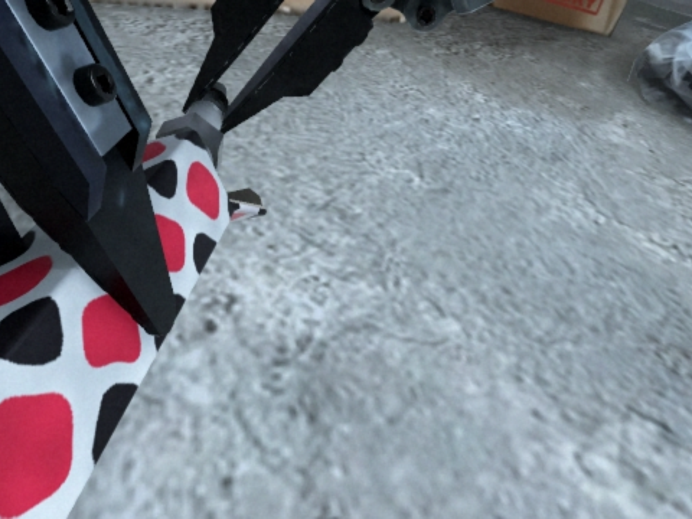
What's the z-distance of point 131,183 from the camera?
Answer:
86 millimetres
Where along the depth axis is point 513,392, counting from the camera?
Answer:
157 millimetres
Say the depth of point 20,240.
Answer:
97 millimetres
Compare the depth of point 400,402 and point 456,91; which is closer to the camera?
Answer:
point 400,402
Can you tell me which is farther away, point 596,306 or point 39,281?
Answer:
point 596,306
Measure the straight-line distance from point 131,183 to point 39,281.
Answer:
20 millimetres
